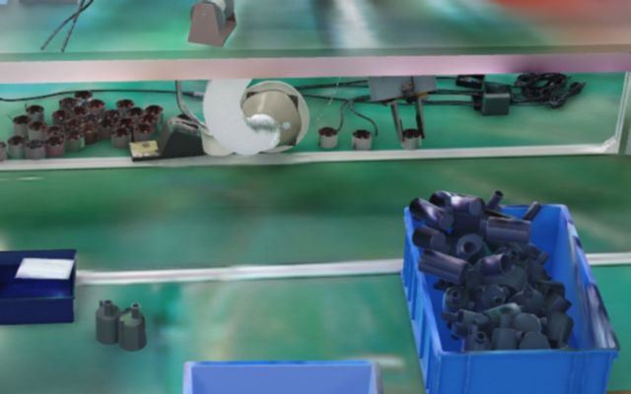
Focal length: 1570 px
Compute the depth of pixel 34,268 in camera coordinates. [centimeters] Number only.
314
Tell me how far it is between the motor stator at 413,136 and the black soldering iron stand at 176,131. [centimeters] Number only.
54
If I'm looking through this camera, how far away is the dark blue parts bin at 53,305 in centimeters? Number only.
307
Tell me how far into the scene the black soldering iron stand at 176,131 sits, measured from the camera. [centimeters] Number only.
359
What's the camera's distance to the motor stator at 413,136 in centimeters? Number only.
360
